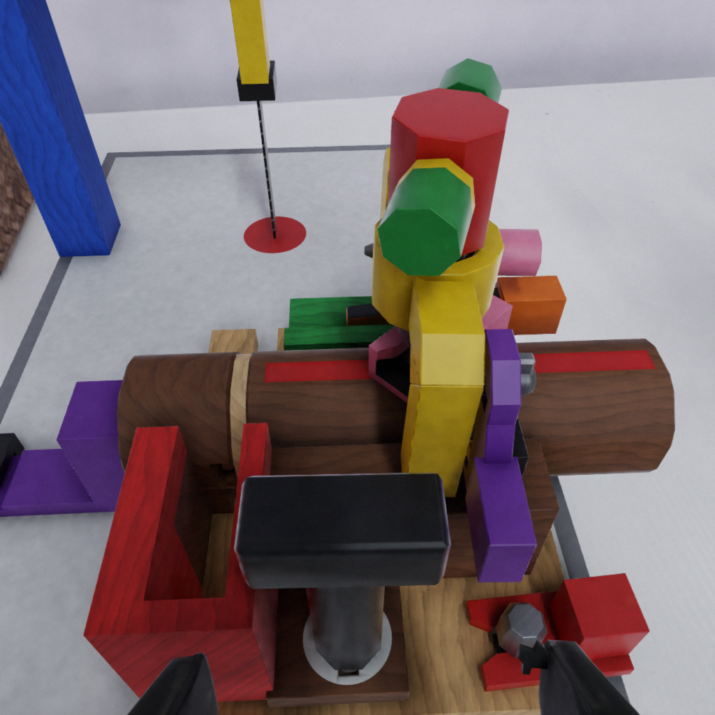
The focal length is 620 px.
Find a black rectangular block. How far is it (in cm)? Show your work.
Position in the image: (310, 548)
Edges: (242, 575), (445, 571)
Size in pixels = sqrt((445 - 242)^2 + (575 - 571)^2) = 203 px
Physical size: about 4.1 cm
Depth = focal length * physical size / size in pixels = 620 * 4.1 / 203 = 12.5 cm
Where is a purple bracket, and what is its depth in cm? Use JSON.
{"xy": [490, 494], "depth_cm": 13.6}
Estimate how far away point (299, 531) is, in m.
0.120
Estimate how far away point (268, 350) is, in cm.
27.7
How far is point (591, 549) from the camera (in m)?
0.292
